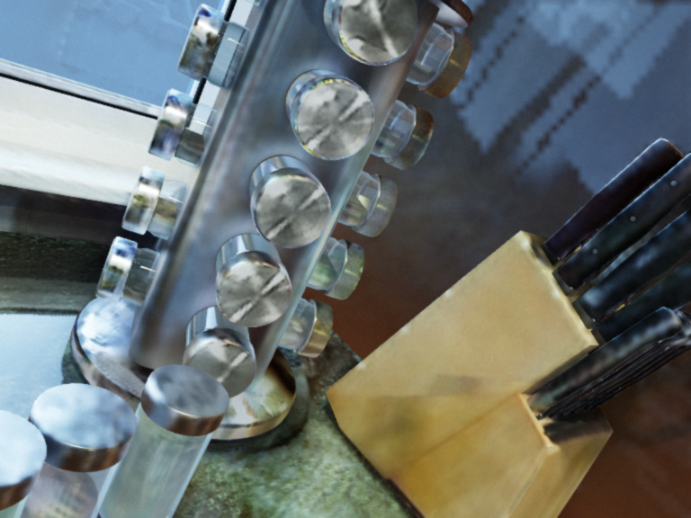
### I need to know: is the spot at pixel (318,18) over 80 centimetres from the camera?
No.

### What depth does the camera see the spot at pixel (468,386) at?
Roughly 43.8 centimetres.

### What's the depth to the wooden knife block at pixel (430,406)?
Roughly 45.8 centimetres.

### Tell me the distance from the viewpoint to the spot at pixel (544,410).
Roughly 40.5 centimetres.

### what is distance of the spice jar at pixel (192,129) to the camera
Roughly 41.1 centimetres.

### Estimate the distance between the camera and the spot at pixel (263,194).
Roughly 35.8 centimetres.

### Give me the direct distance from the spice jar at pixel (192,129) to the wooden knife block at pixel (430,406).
Roughly 25.7 centimetres.

